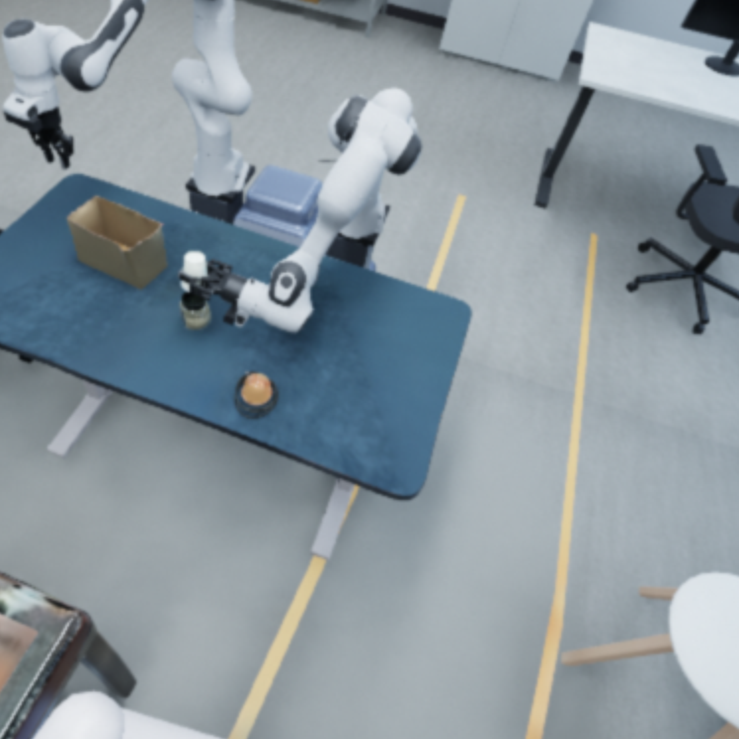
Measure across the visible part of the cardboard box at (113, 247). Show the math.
Physical size: about 20.1 cm
Endpoints: (103, 272), (131, 209)
Size in pixels = sqrt((131 - 103)^2 + (272 - 209)^2) = 69 px
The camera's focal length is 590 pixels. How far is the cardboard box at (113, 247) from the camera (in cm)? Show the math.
Distance from the camera = focal length * physical size / size in pixels = 590 * 20.1 / 69 = 171.9 cm
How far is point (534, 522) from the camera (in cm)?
222.3
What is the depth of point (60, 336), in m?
1.589
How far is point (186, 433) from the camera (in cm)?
230.7
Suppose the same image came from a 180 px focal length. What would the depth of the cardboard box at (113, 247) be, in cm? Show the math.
Distance from the camera = focal length * physical size / size in pixels = 180 * 20.1 / 69 = 52.4 cm
